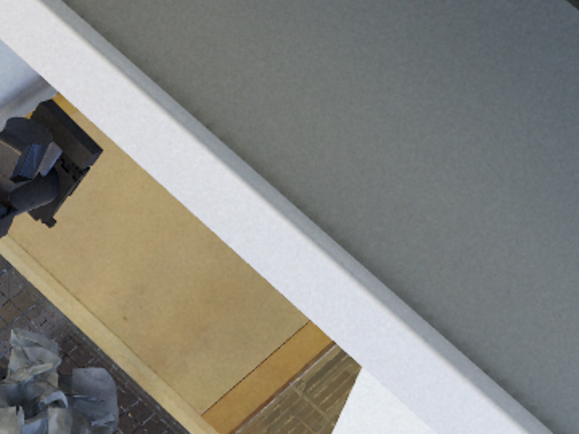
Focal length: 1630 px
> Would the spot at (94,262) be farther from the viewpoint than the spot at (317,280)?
Yes
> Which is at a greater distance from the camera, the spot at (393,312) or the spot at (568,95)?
The spot at (393,312)
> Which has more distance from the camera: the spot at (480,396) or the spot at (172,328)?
The spot at (172,328)
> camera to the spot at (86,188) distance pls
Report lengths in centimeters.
251 cm
